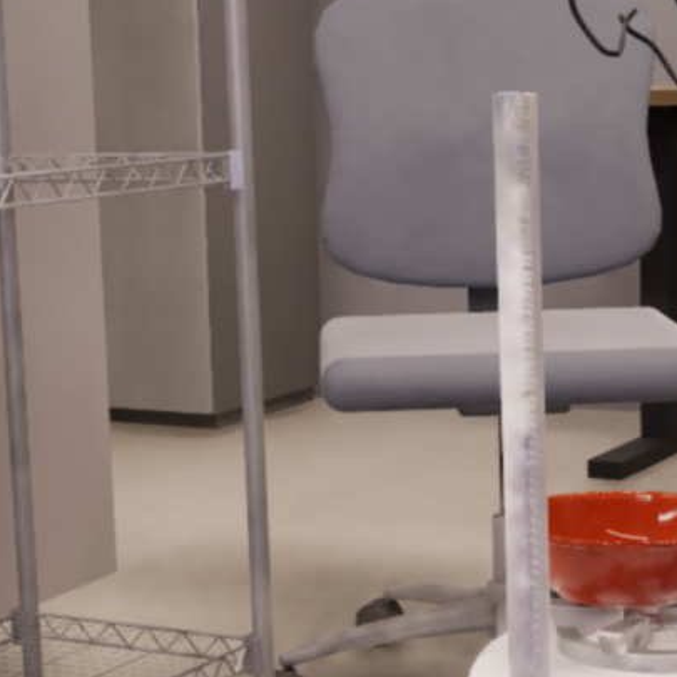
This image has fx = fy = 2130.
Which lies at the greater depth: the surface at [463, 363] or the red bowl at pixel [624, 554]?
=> surface at [463, 363]
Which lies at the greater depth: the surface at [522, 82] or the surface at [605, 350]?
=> surface at [522, 82]
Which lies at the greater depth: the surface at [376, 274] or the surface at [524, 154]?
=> surface at [376, 274]
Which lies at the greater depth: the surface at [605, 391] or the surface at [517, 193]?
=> surface at [605, 391]
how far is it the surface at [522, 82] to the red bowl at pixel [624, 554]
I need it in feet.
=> 5.5
